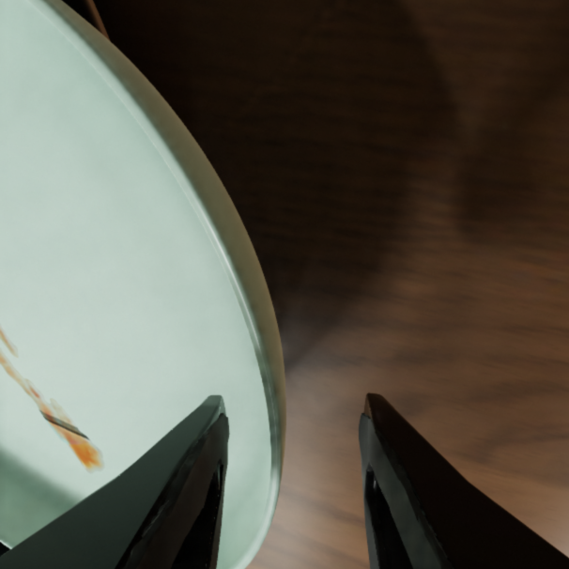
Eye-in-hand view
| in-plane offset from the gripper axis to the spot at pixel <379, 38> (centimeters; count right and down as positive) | [+1.9, -7.3] |
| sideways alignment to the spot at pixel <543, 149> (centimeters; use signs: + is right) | +5.8 |
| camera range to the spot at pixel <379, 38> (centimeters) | 10.3 |
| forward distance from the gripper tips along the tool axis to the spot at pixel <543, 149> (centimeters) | 3.7 |
